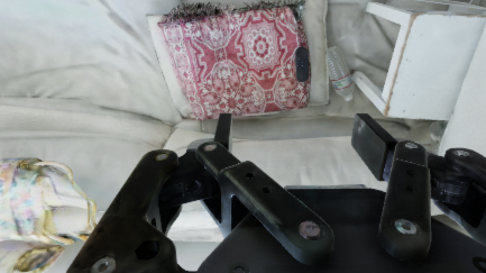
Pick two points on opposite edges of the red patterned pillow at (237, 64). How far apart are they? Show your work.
Actual size ≈ 36.0 cm
Edge pixels: (230, 3), (243, 116)
Size in the image = √((243 - 230)² + (116 - 3)²) = 114 px
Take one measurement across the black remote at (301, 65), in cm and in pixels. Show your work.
Actual size ≈ 11.0 cm
Edge pixels: (301, 47), (301, 82)
Size in the image = 82 - 47 = 35 px
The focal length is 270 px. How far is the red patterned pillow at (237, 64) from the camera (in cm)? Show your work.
Depth = focal length · actual size / size in the image = 270 · 36.0 / 114 = 85.3 cm
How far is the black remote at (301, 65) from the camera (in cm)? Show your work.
Depth = focal length · actual size / size in the image = 270 · 11.0 / 35 = 84.9 cm
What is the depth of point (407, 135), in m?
1.10
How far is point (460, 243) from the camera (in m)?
0.07
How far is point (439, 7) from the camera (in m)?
0.88
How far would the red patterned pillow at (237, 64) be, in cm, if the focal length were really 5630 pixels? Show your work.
Depth = focal length · actual size / size in the image = 5630 · 36.0 / 114 = 1777.9 cm
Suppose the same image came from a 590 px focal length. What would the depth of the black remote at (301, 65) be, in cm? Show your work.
Depth = focal length · actual size / size in the image = 590 · 11.0 / 35 = 185.4 cm
